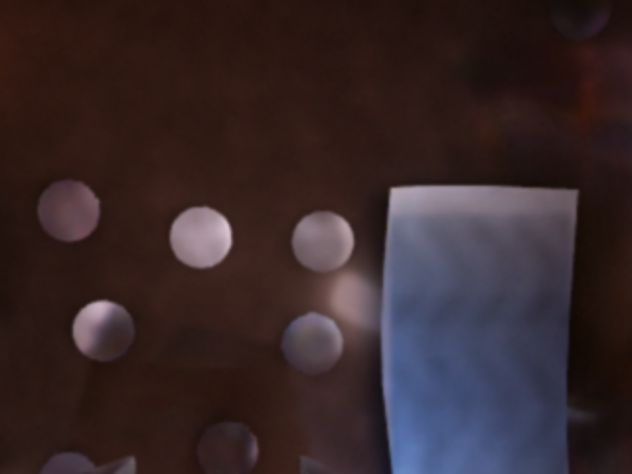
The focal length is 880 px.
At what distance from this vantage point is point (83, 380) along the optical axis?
1.159 ft

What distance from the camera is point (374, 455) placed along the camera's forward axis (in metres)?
0.362

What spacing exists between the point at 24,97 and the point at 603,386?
0.856 feet

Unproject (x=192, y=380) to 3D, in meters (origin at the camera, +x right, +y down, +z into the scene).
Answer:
(-0.050, 0.058, 0.356)

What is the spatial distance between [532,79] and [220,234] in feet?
0.454

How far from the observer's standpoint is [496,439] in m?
0.354

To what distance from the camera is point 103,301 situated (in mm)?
348

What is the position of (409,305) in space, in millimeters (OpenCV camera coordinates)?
(37, 27, 347)

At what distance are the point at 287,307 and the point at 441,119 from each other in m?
0.097

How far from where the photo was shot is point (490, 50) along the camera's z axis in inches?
13.79

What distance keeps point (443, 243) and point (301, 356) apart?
7.2 centimetres

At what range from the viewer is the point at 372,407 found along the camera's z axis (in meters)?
0.361

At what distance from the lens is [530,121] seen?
354 mm

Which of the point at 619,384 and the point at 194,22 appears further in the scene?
the point at 619,384

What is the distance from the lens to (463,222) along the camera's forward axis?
343 millimetres
